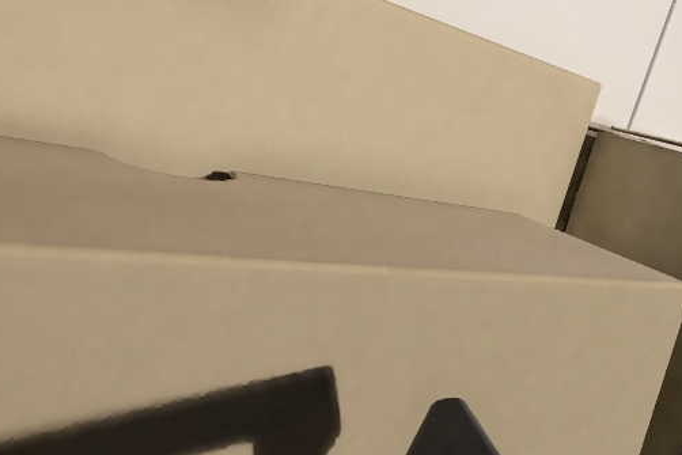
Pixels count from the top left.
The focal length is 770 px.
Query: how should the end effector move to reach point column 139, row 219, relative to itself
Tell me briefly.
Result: That's 4.8 cm to the left, 2.5 cm up and 1.9 cm forward.
